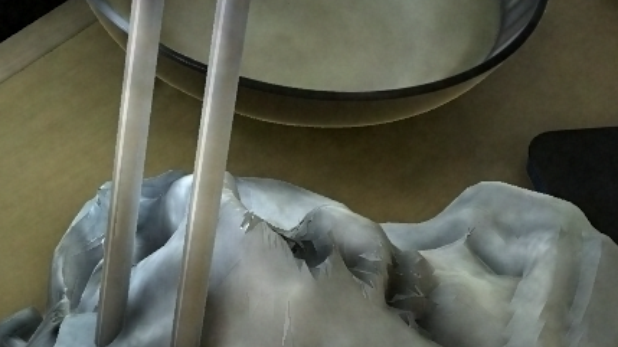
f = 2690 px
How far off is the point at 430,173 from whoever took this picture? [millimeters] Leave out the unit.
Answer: 1063
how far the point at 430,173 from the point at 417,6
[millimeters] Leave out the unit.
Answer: 89
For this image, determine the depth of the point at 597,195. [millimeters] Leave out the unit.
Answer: 1049
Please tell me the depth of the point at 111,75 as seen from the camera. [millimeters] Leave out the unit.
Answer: 1080
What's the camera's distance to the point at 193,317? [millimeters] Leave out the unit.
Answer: 866
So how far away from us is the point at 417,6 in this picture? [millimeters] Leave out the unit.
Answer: 1119
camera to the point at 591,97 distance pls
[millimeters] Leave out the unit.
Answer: 1115
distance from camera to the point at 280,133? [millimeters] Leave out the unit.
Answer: 1068
